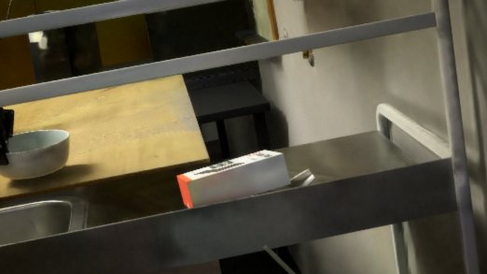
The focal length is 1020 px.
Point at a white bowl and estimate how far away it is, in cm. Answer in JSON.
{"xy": [49, 152], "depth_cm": 213.4}
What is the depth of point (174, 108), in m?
2.764
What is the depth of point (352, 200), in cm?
163.0
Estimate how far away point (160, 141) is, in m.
2.376
